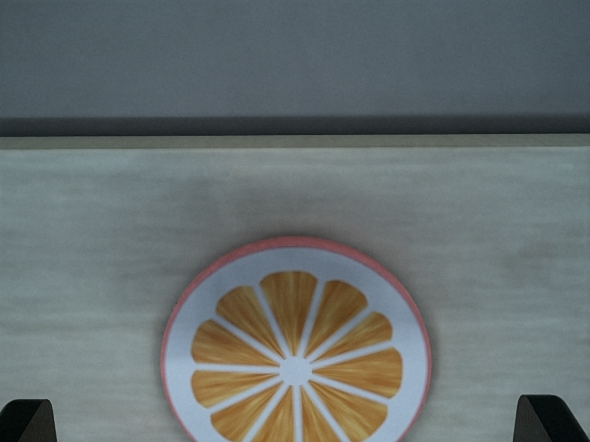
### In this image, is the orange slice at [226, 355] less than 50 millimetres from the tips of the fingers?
Yes.

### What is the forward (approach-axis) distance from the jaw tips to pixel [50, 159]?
Approx. 32 millimetres.

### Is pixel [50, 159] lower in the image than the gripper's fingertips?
No.

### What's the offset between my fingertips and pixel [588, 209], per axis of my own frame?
Right 62 millimetres, then up 28 millimetres, then forward 30 millimetres.

